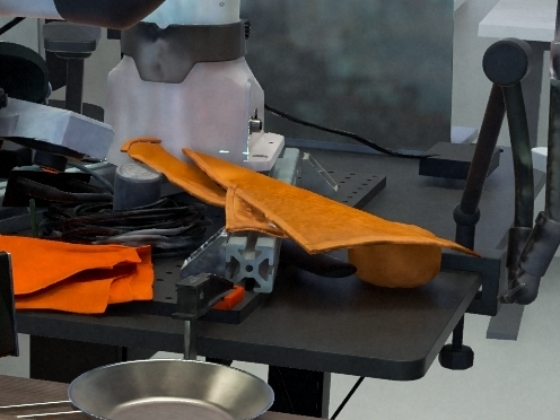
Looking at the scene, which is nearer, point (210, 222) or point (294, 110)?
point (210, 222)

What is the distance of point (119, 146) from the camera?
5.112 feet

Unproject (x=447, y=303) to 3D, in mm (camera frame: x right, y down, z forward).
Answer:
(144, 80, 1386)

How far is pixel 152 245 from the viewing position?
1.413 metres

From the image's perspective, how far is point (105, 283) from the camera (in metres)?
1.314

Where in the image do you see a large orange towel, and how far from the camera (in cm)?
[376, 254], 140.8 cm

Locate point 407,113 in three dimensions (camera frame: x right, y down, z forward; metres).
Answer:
(0.159, -0.121, 2.013)

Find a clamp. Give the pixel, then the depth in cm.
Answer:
(226, 298), 128.9 cm

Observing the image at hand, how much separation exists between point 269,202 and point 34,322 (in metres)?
0.244

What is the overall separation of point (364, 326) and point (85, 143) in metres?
0.436

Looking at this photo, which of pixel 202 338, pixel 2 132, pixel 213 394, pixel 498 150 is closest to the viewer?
pixel 2 132

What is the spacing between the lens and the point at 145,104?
60.33 inches

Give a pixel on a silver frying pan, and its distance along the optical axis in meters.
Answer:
(141, 408), 1.105 meters

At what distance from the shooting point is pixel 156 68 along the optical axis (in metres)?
1.519

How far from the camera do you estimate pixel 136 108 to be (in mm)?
1540

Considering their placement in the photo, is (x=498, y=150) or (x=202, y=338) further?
(x=498, y=150)

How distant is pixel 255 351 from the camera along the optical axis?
49.20 inches

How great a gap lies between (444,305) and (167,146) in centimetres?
32.2

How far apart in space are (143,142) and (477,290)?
341 mm

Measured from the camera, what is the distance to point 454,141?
210.2 centimetres
